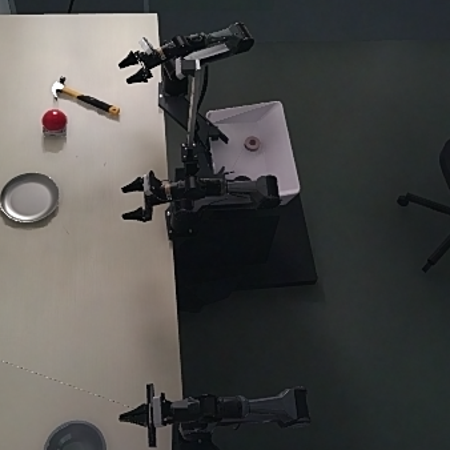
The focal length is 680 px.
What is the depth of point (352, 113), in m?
3.68
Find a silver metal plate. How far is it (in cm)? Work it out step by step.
Pixel: (25, 193)
Edges: (0, 197), (59, 197)
Apparent span = 59 − 0 = 59 px
True span ≈ 20.3 cm
Depth = focal length × true span ÷ apparent span = 680 × 20.3 ÷ 59 = 234.0 cm
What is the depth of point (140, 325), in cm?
214.4
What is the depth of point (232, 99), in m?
3.67
